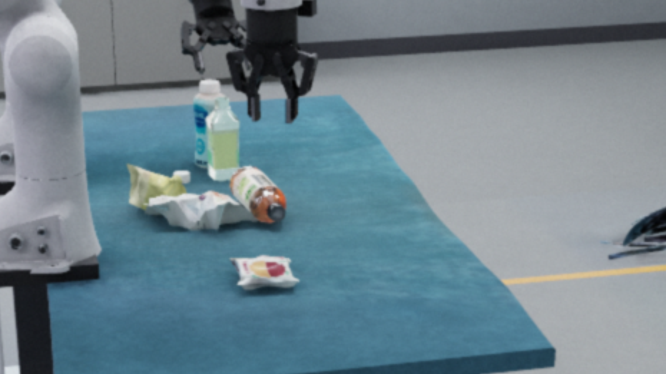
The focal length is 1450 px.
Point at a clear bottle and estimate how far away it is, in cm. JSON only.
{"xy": [225, 141], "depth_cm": 276.3}
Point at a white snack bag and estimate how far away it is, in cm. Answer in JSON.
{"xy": [188, 208], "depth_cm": 250.8}
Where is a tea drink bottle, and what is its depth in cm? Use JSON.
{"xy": [255, 181], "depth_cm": 257.0}
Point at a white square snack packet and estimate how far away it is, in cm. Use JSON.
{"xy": [249, 267], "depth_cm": 226.3}
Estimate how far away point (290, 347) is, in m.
2.04
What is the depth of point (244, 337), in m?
2.08
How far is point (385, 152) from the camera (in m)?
2.96
